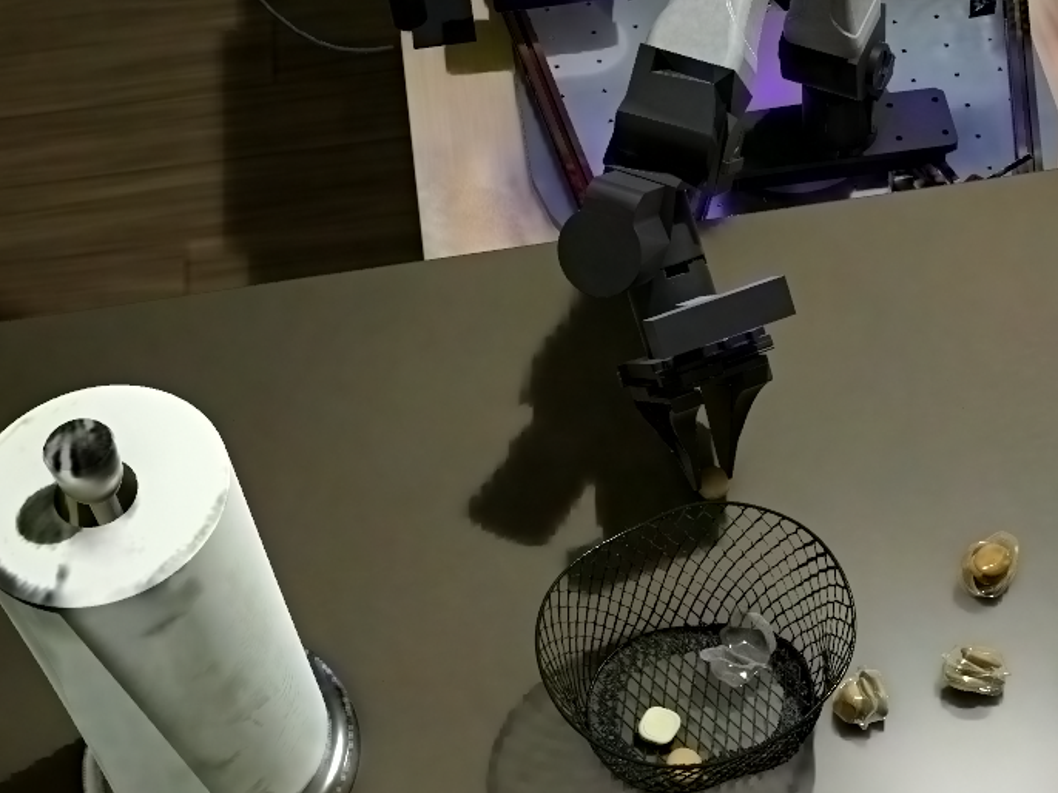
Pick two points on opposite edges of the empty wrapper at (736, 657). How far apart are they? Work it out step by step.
Actual size ≈ 5.0 cm
Opposite edges: (721, 680), (764, 619)
Size in pixels = sqrt((764 - 721)^2 + (680 - 619)^2) = 75 px
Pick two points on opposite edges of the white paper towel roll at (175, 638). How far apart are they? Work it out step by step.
Actual size ≈ 13.3 cm
Opposite edges: (65, 705), (276, 578)
Size in pixels = sqrt((276 - 65)^2 + (705 - 578)^2) = 246 px
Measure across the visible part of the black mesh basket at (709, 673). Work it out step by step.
Actual size ≈ 17.5 cm
Opposite edges: (657, 517), (743, 775)
Size in pixels = sqrt((743 - 657)^2 + (775 - 517)^2) = 272 px
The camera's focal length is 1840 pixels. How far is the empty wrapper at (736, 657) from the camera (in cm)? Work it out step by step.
Distance = focal length * actual size / size in pixels = 1840 * 5.0 / 75 = 122.7 cm
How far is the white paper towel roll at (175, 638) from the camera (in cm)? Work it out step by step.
Distance = focal length * actual size / size in pixels = 1840 * 13.3 / 246 = 99.5 cm
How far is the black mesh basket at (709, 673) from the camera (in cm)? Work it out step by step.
Distance = focal length * actual size / size in pixels = 1840 * 17.5 / 272 = 118.4 cm
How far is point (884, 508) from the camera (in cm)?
128.5
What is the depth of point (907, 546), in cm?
126.6
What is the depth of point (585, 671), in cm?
122.6
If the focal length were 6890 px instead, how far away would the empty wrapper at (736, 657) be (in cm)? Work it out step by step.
Distance = focal length * actual size / size in pixels = 6890 * 5.0 / 75 = 459.3 cm
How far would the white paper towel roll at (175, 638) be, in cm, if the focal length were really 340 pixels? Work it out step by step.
Distance = focal length * actual size / size in pixels = 340 * 13.3 / 246 = 18.4 cm
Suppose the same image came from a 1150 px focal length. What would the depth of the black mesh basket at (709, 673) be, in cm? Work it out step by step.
Distance = focal length * actual size / size in pixels = 1150 * 17.5 / 272 = 74.0 cm
